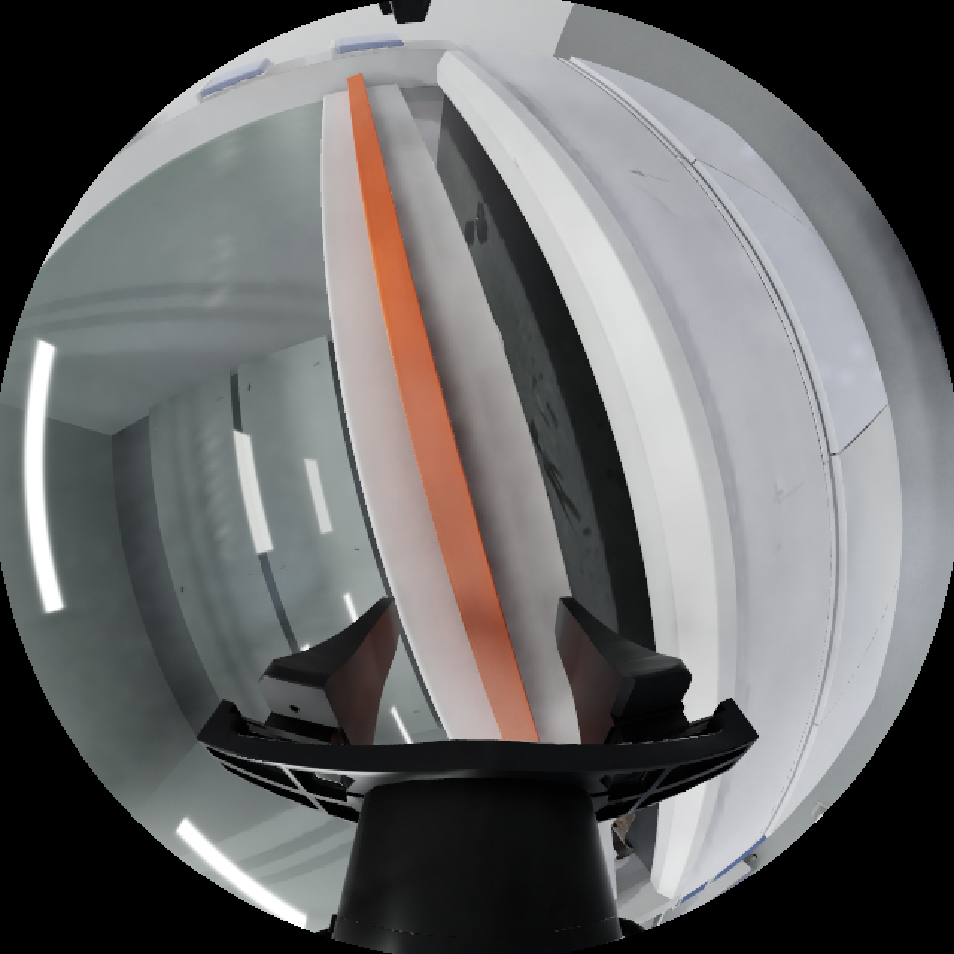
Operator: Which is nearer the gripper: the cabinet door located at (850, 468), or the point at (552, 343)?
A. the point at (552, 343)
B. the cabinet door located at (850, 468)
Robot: A
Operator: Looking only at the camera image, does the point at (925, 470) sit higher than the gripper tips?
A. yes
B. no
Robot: A
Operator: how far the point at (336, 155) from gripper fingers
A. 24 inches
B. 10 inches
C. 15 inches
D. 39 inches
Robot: C
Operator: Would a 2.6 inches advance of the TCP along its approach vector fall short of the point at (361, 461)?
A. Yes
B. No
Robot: B
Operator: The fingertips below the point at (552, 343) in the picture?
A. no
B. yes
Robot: B
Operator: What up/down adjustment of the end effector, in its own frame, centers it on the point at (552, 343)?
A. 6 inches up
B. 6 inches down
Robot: A
